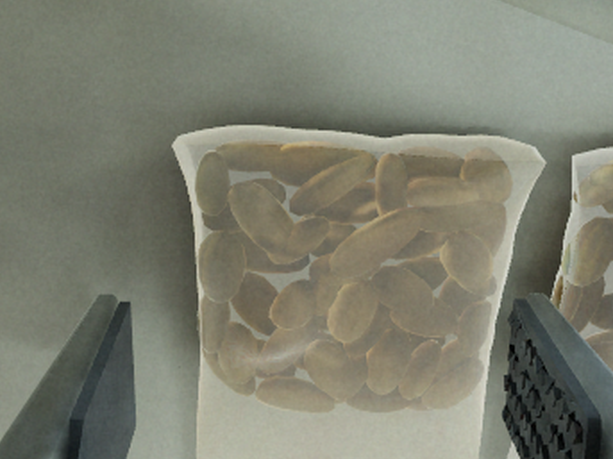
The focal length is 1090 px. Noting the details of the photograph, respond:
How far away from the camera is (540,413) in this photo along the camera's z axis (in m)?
0.169

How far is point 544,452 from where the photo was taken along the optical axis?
0.549 ft

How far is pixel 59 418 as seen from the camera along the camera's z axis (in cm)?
14.4

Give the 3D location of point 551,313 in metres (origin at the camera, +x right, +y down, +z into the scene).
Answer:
(0.041, 0.014, 0.184)

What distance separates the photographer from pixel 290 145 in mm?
183

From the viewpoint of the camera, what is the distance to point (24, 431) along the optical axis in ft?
0.456

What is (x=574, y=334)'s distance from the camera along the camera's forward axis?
0.571 ft

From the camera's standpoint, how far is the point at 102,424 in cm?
16.1

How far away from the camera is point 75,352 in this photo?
0.165 meters

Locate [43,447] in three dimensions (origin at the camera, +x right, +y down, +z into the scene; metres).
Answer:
(-0.033, 0.027, 0.135)

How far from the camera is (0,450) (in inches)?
5.27
